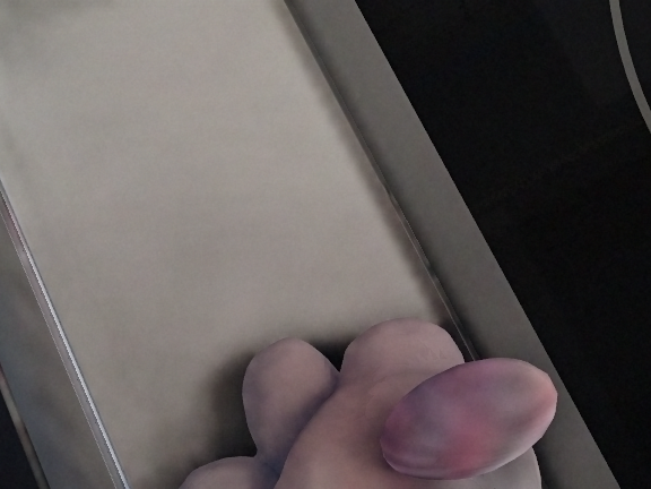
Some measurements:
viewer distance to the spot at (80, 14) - 12.7 centimetres
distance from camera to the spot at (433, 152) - 10.7 centimetres
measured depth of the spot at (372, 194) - 11.2 centimetres
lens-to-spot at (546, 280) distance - 10.1 centimetres
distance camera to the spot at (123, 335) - 11.9 centimetres
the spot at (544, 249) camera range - 10.2 centimetres
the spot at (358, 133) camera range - 11.1 centimetres
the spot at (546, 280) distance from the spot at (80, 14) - 7.5 centimetres
